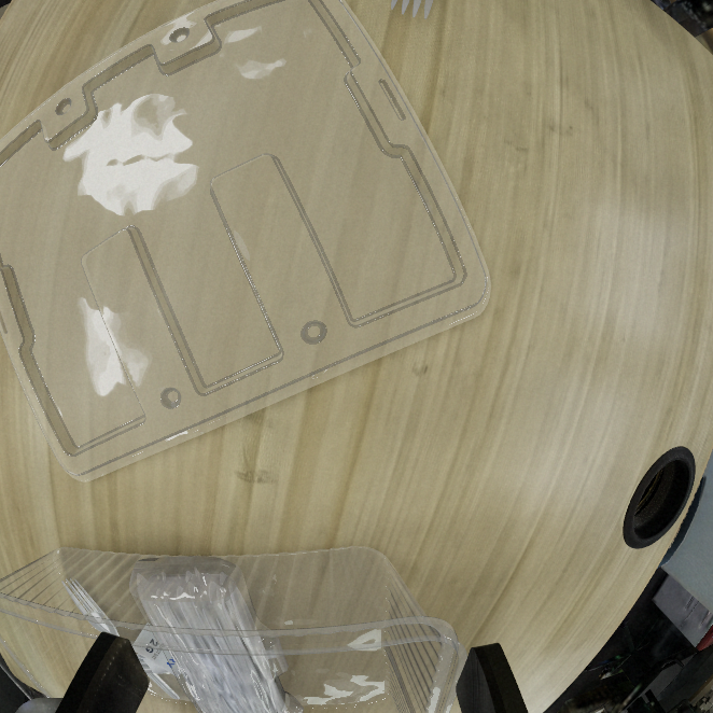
[INFO] the clear packaging lid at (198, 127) left or right of hand: Left
[INFO] pixel (520, 251) left or right of hand: Right
[INFO] pixel (505, 518) left or right of hand: Right
[INFO] pixel (380, 513) left or right of hand: Right
[INFO] the clear packaging lid forward distance from tips along the gripper's pointing direction: 106 millimeters
